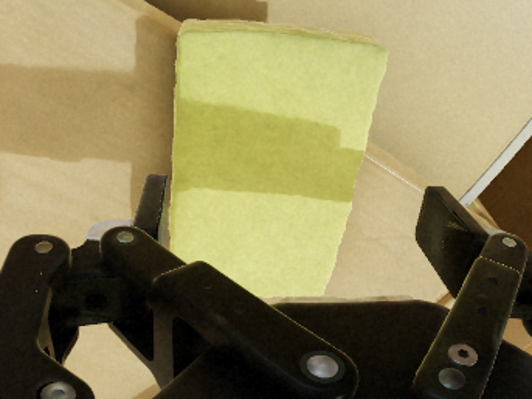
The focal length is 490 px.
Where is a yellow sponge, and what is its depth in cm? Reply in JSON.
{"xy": [252, 93], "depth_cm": 16.2}
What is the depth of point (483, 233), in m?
0.123
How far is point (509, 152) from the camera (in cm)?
24.6
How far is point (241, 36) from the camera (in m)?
0.154
